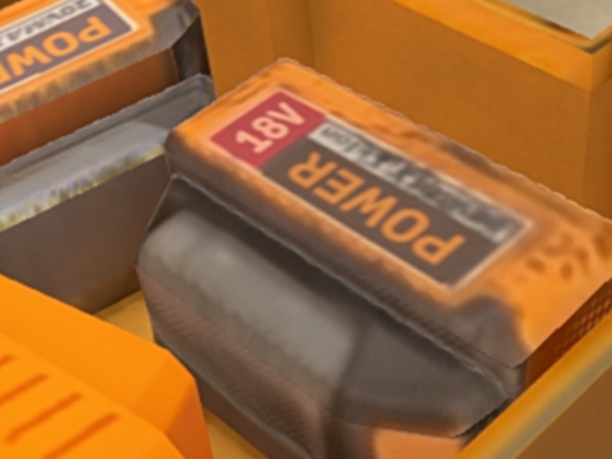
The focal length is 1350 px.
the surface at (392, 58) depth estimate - 406 millimetres
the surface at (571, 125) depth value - 364 millimetres
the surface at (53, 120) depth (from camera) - 378 millimetres
